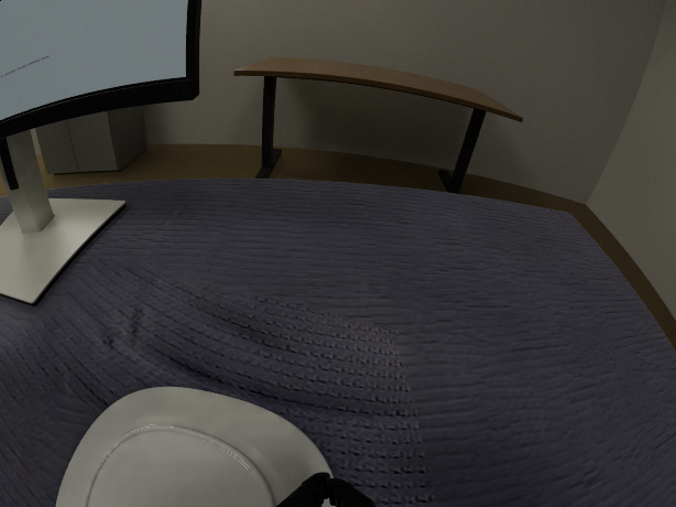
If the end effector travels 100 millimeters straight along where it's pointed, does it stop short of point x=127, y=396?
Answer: No.
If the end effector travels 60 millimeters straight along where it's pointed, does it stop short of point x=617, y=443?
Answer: Yes.
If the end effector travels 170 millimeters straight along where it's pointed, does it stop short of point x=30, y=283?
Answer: No.
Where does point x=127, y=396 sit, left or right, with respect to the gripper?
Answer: Left.
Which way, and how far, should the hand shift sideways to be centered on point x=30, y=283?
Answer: 37.5 centimeters to the left.
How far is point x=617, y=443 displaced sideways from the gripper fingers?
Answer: 23.9 centimeters to the right.
